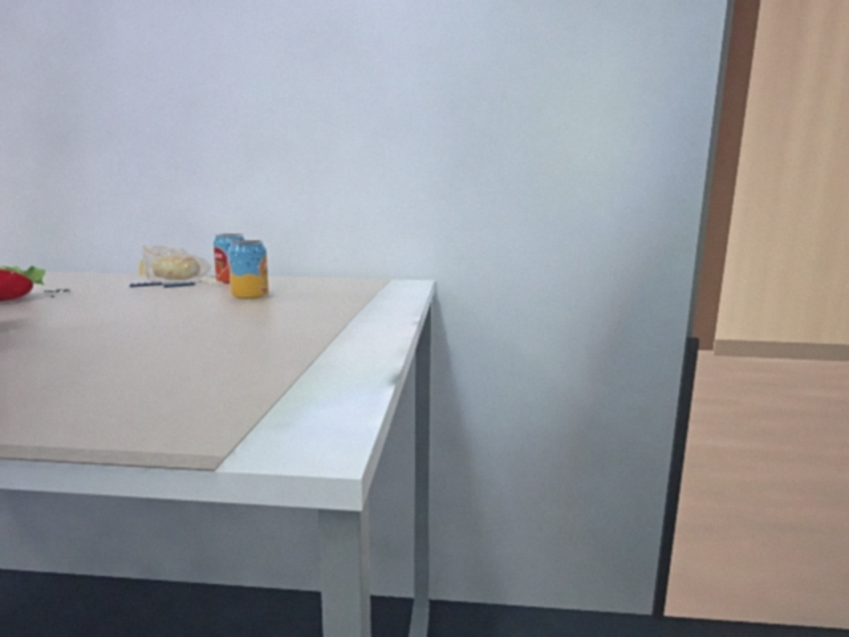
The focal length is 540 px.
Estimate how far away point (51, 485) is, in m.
0.37
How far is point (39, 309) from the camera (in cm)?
80.4
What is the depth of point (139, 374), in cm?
52.8
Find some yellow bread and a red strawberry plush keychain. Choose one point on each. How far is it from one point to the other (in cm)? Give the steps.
Yellow bread: at (183, 271), depth ≈ 104.0 cm
Red strawberry plush keychain: at (15, 284), depth ≈ 84.8 cm
Difference in the image plane ≈ 18.2 cm
Depth difference = 104.0 − 84.8 = 19.2 cm
Distance = √(difference in the image plane² + depth difference²) = √(18.2² + 19.2²) = 26.5 cm
